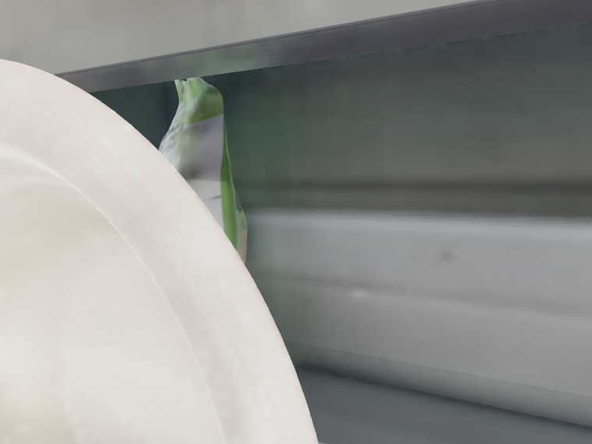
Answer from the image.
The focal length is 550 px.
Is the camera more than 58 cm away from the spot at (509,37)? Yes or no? no
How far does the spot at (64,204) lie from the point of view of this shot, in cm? Looks like 12.9 cm.
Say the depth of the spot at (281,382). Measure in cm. About 6.5 cm from the camera.
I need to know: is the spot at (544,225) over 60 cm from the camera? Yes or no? no
